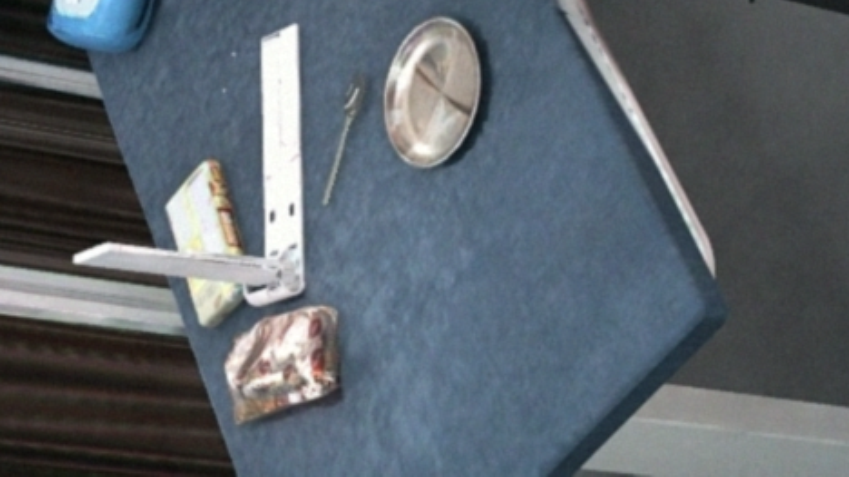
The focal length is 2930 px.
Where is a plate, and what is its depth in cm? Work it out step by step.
Location: (445, 82)
Endpoints: (408, 163), (456, 20)
Apparent size = sqrt((456 - 408)**2 + (163 - 20)**2) = 151 px
True size ~ 13.9 cm
Distance = focal length * true size / apparent size = 2930 * 13.9 / 151 = 269.7 cm
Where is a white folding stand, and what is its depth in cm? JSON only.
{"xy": [184, 263], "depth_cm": 274.0}
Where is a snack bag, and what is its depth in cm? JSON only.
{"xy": [263, 358], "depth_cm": 276.9}
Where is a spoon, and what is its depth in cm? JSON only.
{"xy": [358, 100], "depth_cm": 277.7}
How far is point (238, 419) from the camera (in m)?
2.825
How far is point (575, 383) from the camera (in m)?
2.474
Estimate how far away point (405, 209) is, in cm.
269.6
